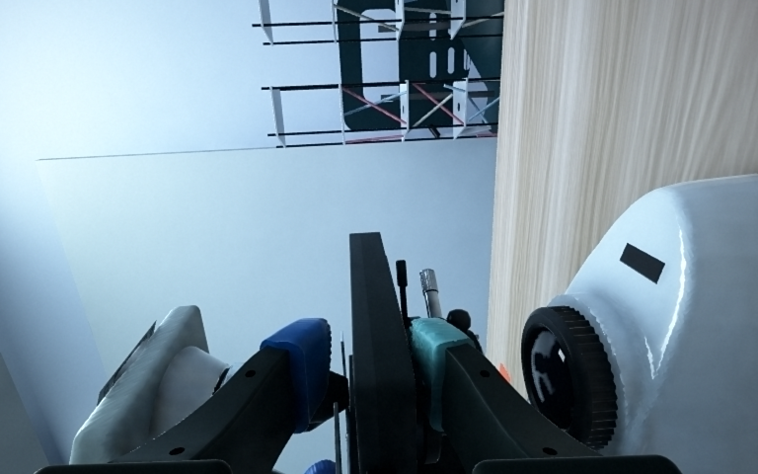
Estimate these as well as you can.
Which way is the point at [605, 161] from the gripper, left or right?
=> Confirmed: right.
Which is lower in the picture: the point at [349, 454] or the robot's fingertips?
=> In the picture, the point at [349, 454] appears lower than the robot's fingertips.
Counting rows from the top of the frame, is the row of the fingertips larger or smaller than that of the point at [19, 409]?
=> The row number is smaller for the fingertips.
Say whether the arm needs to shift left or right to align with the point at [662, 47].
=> Easy: right.
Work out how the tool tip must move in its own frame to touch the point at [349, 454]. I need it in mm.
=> Roughly 12mm to the left, 94mm down and 30mm forward.
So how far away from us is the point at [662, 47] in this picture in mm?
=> 227mm or so.
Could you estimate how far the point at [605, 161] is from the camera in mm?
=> Depth: 284mm.
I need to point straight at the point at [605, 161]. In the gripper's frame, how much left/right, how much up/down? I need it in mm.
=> Aligning the claw with the point at [605, 161] in the tool frame takes 158mm to the right and 31mm up.
